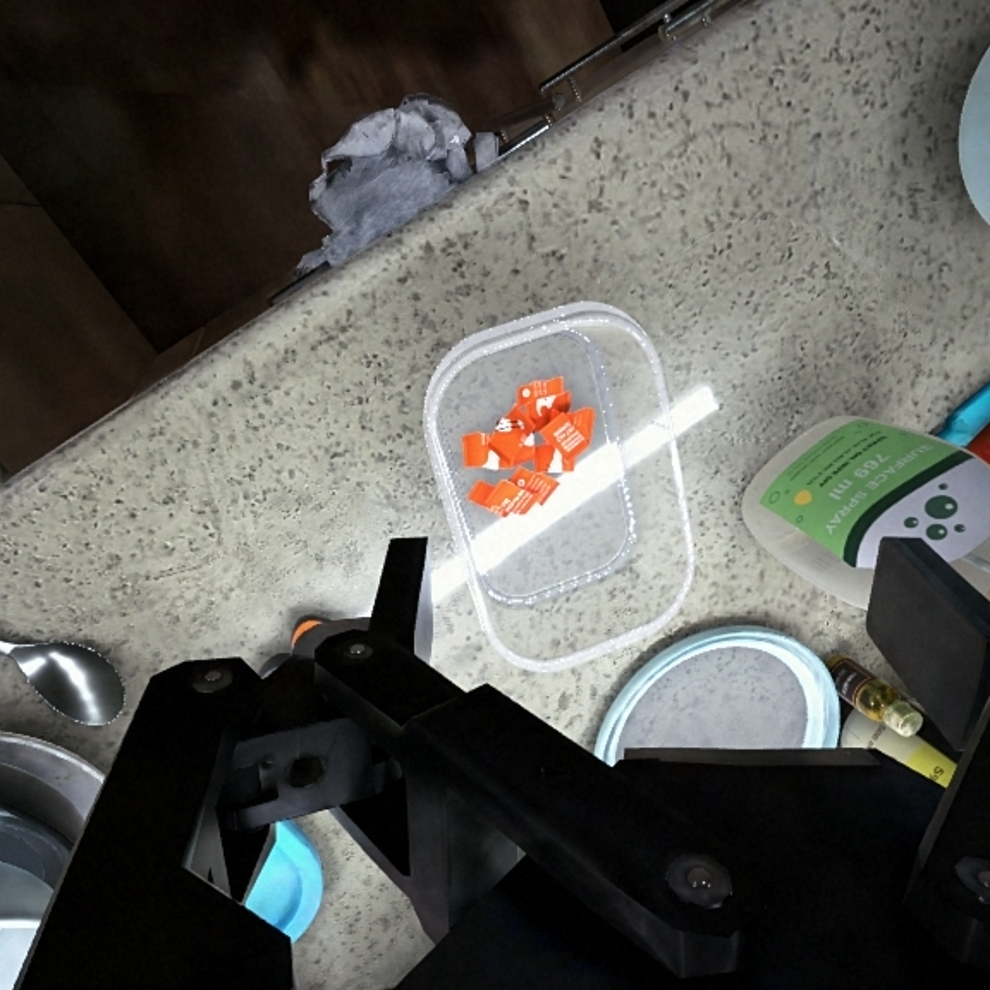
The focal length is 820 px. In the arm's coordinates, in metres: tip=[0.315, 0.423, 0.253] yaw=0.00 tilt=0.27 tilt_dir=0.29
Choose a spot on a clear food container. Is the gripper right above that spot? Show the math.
Clear food container: at (566, 581)
Spot straight below the gripper: (404, 350)
Gap right in the image ≈ 0.095 m
Gap up in the image ≈ -0.147 m
Image right, in the arm's axes = (cos(yaw), sin(yaw)) = (cos(0.00), sin(0.00)) = (1.000, 0.000)
Image up, in the arm's axes = (-sin(yaw), cos(yaw)) = (0.000, 1.000)
Move = gap right · image right + gap up · image up = 0.095 · (1.000, 0.000) + (-0.147) · (0.000, 1.000) = (0.095, -0.147) m
Goal = tip + move = (0.315, 0.423) + (0.095, -0.147) = (0.410, 0.276) m
Length of the move = √(0.095² + (-0.147)²) = 0.175 m
Lined up (within 0.02 m)? 0.175 ≥ 0.02, so no
